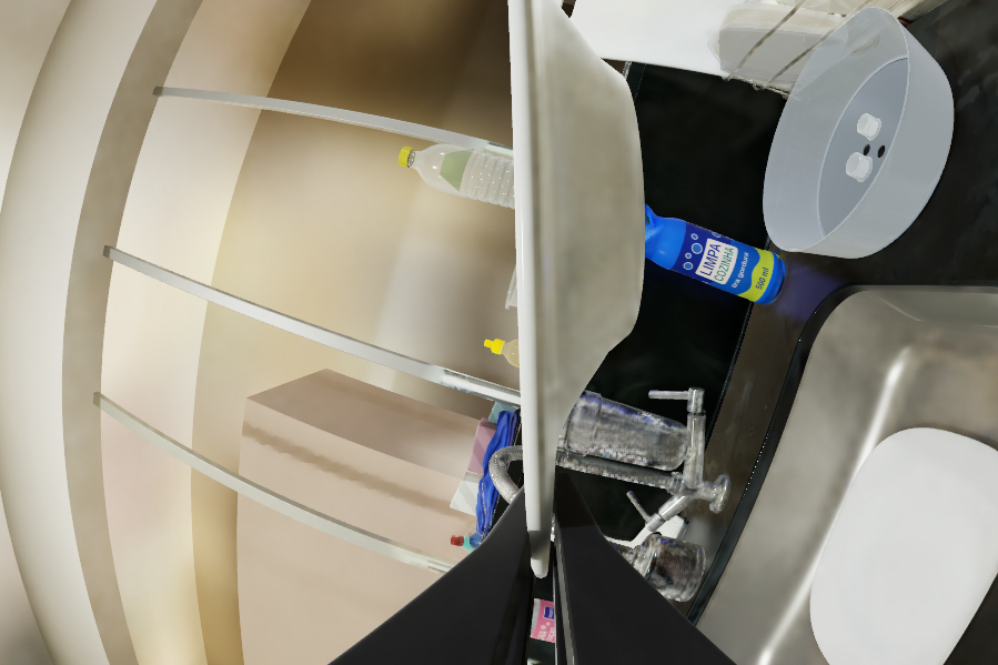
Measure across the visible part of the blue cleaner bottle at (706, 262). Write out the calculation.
Physical span ≈ 6.2 cm
Edges: (700, 280), (718, 233)
Span in pixels = sqrt((718 - 700)^2 + (280 - 233)^2) = 50 px
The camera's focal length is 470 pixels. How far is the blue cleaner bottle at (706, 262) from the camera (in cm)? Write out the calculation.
Depth = focal length * physical span / span in pixels = 470 * 6.2 / 50 = 58.3 cm
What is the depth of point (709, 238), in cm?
53.6
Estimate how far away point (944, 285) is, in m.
0.27
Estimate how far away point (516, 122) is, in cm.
6.1
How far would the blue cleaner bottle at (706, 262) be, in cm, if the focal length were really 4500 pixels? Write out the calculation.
Depth = focal length * physical span / span in pixels = 4500 * 6.2 / 50 = 558.0 cm
